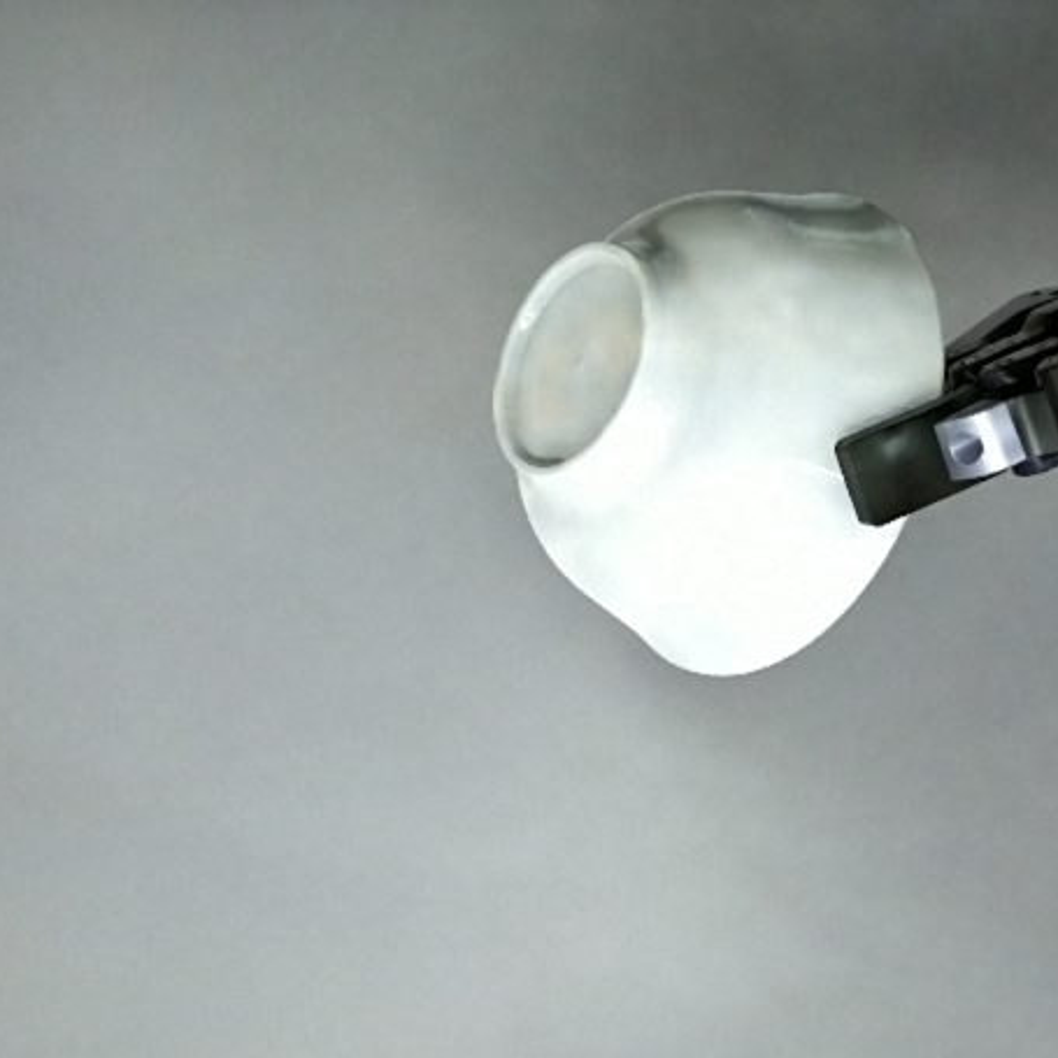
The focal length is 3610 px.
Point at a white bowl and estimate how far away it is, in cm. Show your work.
Position in the image: (747, 312)
Opposite edges: (718, 190), (718, 673)
Size in pixels = 673 - 190 = 483 px
Actual size ≈ 11.8 cm
Depth = focal length · actual size / size in pixels = 3610 · 11.8 / 483 = 88.2 cm
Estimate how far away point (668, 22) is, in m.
1.085
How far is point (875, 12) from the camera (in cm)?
108.7
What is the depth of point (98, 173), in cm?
104.8
